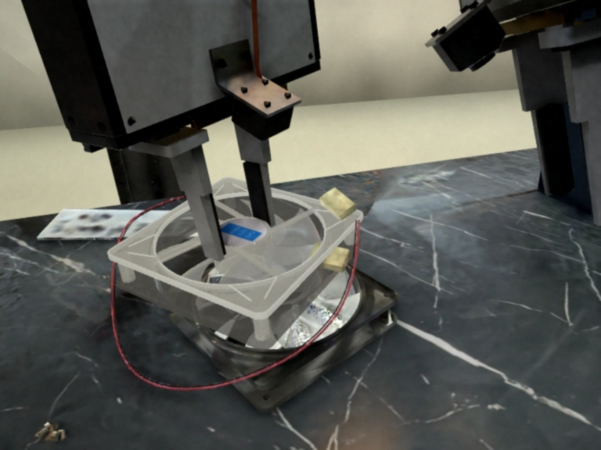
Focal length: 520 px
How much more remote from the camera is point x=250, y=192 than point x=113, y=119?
roughly 11.3 cm

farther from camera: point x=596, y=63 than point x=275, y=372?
no

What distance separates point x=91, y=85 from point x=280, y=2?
roughly 12.3 cm

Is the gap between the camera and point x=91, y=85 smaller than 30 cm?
yes

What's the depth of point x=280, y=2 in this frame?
roughly 29.2 cm

